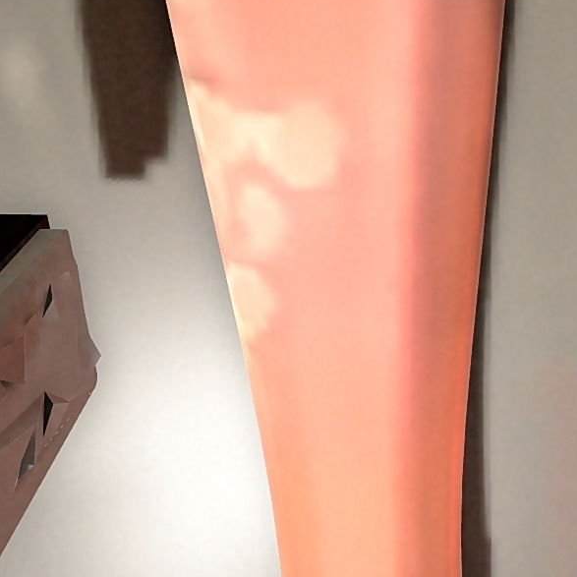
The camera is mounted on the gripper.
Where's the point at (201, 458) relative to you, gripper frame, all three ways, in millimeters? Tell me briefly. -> Looks like 22 millimeters left, 30 millimeters down and 18 millimeters forward.
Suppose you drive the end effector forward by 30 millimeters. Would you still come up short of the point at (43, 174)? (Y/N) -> N
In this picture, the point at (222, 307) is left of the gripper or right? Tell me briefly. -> The point at (222, 307)? left.
